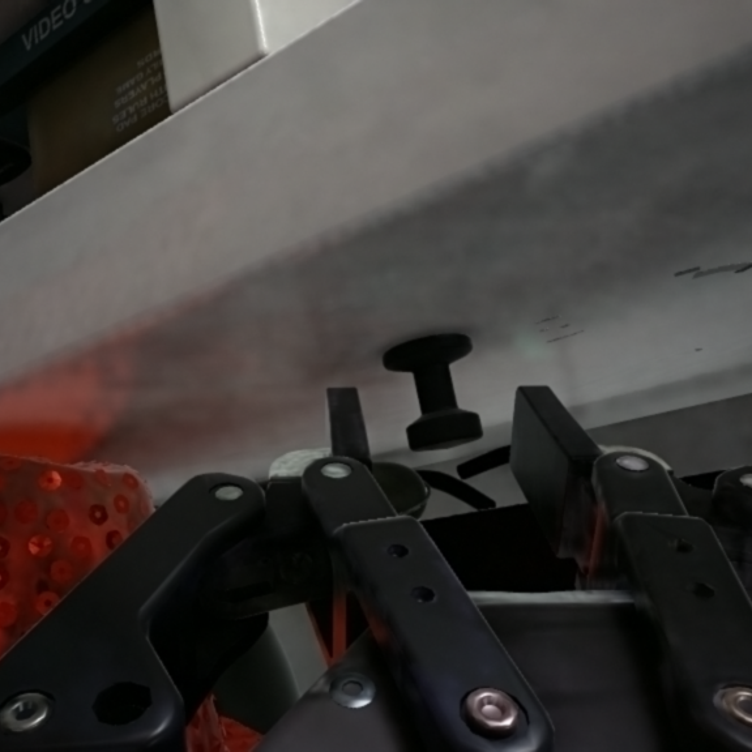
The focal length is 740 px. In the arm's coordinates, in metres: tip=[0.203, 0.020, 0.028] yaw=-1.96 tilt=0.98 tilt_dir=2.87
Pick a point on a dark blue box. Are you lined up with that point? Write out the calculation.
Dark blue box: pixel (69, 24)
Where the gripper would land if lowered vertically: (420, 356)
Offset right in the image ~ -0.093 m
Offset up in the image ~ -0.099 m, after correcting for the viewing angle (in raw pixels, the point is above the landing spot)
Image right, in the arm's axes = (cos(yaw), sin(yaw)) = (cos(-1.96), sin(-1.96)) = (-0.379, -0.925)
Image up, in the arm's axes = (-sin(yaw), cos(yaw)) = (0.925, -0.379)
Move = offset right * image right + offset up * image up = -0.093 * (-0.379, -0.925) + (-0.099) * (0.925, -0.379) = (-0.056, 0.124) m
New position = tip + move = (0.203, 0.020) + (-0.056, 0.124) = (0.147, 0.144) m
Distance to move = sqrt((-0.056)**2 + 0.124**2) = 0.136 m
Lined up (within 0.02 m)? 0.136 >= 0.02, so no
